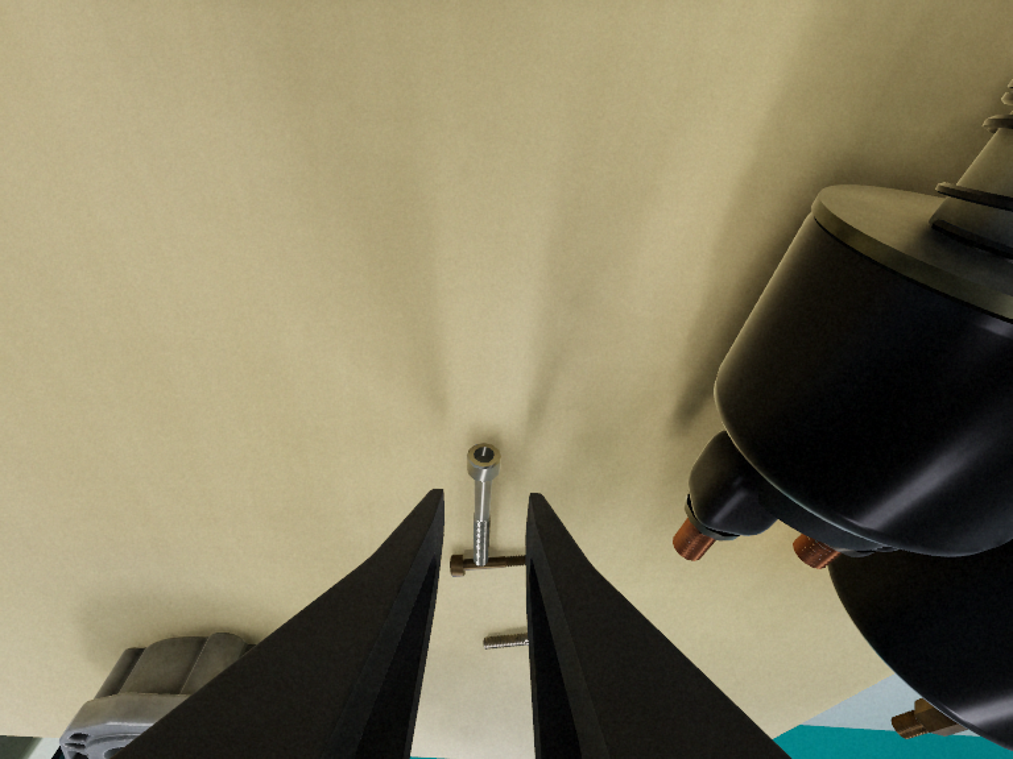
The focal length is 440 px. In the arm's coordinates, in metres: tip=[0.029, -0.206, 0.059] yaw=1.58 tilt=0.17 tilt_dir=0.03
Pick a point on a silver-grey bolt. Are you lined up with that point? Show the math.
Silver-grey bolt: pixel (491, 463)
Spot straight below the gripper: (487, 479)
Offset right in the picture ≈ 0.001 m
Offset up in the picture ≈ 0.005 m
Picture right, in the arm's axes = (cos(yaw), sin(yaw)) = (cos(1.58), sin(1.58)) = (-0.009, 1.000)
Picture up, in the arm's axes = (-sin(yaw), cos(yaw)) = (-1.000, -0.009)
Move = offset right × picture right + offset up × picture up = 0.001 × (-0.009, 1.000) + 0.005 × (-1.000, -0.009) = (-0.005, 0.001) m
Goal = tip + move = (0.029, -0.206) + (-0.005, 0.001) = (0.024, -0.205) m
Distance to move = √((-0.005)² + 0.001²) = 0.005 m
Lined up (within 0.02 m)? 0.005 < 0.02, so yes
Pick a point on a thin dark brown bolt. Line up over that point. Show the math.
Thin dark brown bolt: pixel (501, 562)
Spot straight below the gripper: (487, 479)
Offset right in the picture ≈ 0.007 m
Offset up in the picture ≈ -0.049 m
Picture right, in the arm's axes = (cos(yaw), sin(yaw)) = (cos(1.58), sin(1.58)) = (-0.009, 1.000)
Picture up, in the arm's axes = (-sin(yaw), cos(yaw)) = (-1.000, -0.009)
Move = offset right × picture right + offset up × picture up = 0.007 × (-0.009, 1.000) + (-0.049) × (-1.000, -0.009) = (0.049, 0.007) m
Goal = tip + move = (0.029, -0.206) + (0.049, 0.007) = (0.078, -0.199) m
Distance to move = √(0.049² + 0.007²) = 0.049 m
Lined up already (within 0.02 m)? 0.049 ≥ 0.02, so no
